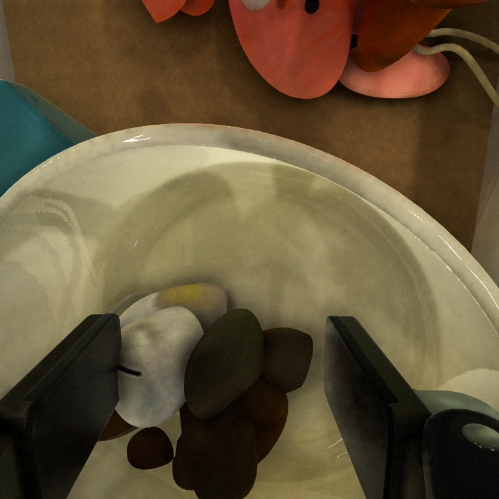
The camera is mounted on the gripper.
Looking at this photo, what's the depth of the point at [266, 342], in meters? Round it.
Approx. 0.10 metres
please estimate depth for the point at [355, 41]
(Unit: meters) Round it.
Approx. 0.10 metres
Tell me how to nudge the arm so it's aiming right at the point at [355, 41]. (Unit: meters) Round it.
Right by 0.04 metres; up by 0.08 metres
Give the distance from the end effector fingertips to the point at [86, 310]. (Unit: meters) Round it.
Approx. 0.06 metres
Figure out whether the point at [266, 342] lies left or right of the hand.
Right
